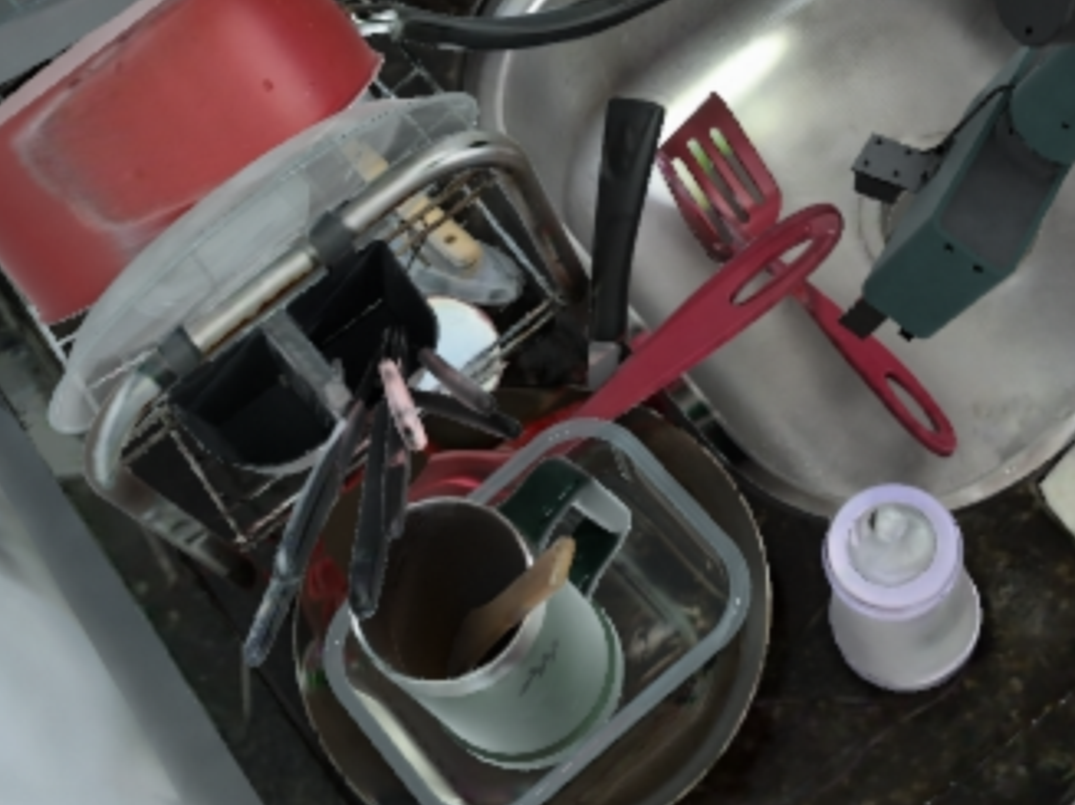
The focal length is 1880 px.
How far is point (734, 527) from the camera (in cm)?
96.7
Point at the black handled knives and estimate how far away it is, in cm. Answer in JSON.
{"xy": [399, 405], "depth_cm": 75.2}
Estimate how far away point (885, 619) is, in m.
0.827
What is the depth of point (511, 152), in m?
0.833
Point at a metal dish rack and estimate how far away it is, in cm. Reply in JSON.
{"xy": [557, 257], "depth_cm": 93.5}
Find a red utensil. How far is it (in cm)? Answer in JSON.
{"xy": [724, 317], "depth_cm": 95.0}
